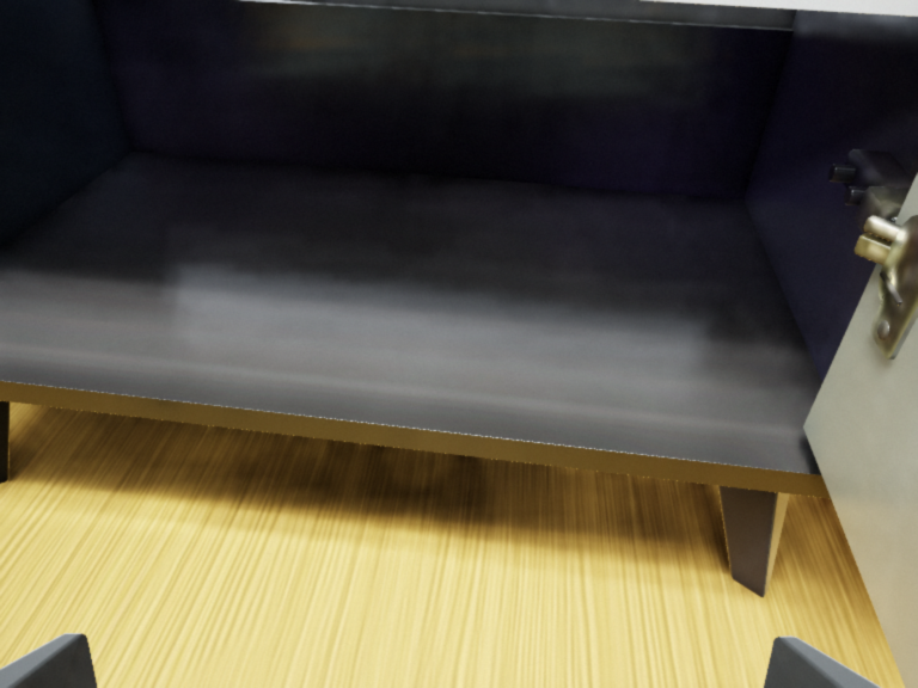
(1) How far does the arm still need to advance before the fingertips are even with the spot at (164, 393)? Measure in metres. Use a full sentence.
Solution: Counting only the direction the gripper points, the spot at (164, 393) is ahead of the jaw tips by 0.243 metres.
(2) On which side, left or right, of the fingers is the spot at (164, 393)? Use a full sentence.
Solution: Aligning the TCP with the spot at (164, 393) requires a shift to the left.
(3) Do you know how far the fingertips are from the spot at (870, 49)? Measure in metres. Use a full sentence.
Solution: Measured from the fingertips, the spot at (870, 49) is 0.382 metres away.
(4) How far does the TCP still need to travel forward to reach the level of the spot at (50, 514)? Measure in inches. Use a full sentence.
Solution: In the gripper's forward direction, the gap from the tips to the spot at (50, 514) measures 11.9 inches.
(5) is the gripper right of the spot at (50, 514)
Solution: Yes
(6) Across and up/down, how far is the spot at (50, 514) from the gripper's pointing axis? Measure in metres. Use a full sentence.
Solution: In the gripper's own frame, pointing the fingers straight at the spot at (50, 514) calls for a shift of 0.249 metres left and 0.172 metres down.
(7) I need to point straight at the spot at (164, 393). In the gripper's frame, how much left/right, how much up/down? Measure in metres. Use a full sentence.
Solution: In the gripper's own frame, pointing the fingers straight at the spot at (164, 393) calls for a shift of 0.140 metres left and 0.064 metres down.
